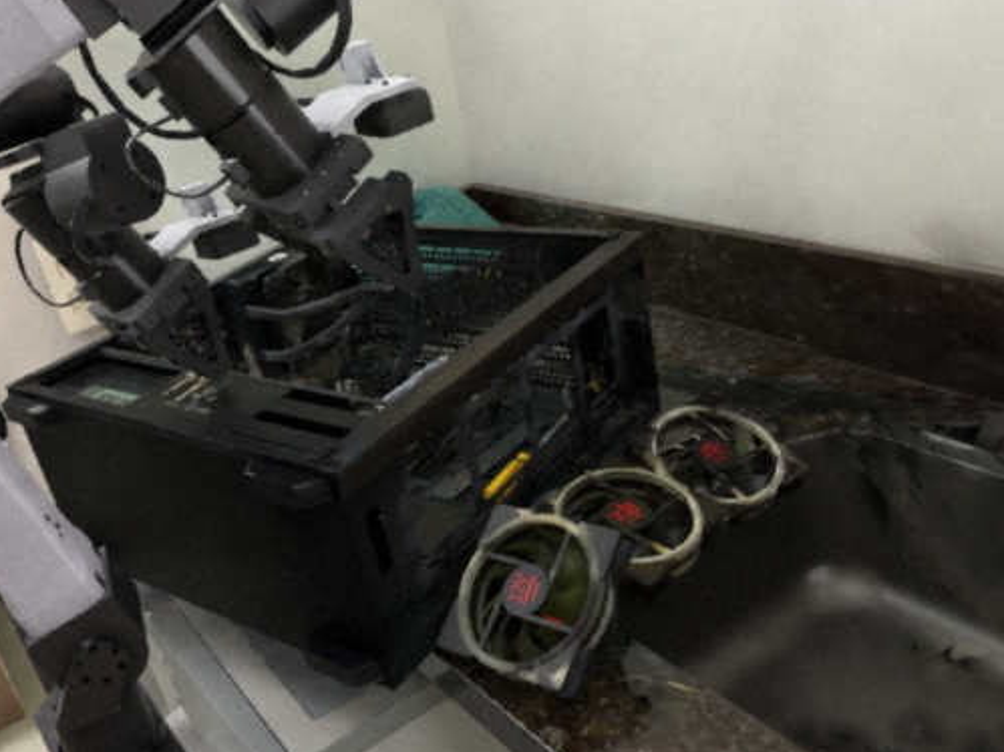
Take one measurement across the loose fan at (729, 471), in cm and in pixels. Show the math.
Actual span ≈ 12.2 cm
Opposite edges: (661, 418), (770, 504)
Span in the image = √((770 − 661)² + (504 − 418)²) = 139 px
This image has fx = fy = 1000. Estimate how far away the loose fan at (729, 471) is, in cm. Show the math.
Distance = focal length × actual span / span in the image = 1000 × 12.2 / 139 = 87.8 cm
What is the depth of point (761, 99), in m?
1.044
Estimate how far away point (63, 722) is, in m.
0.647
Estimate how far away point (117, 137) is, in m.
0.645
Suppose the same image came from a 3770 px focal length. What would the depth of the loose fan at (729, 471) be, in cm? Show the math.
Distance = focal length × actual span / span in the image = 3770 × 12.2 / 139 = 330.9 cm
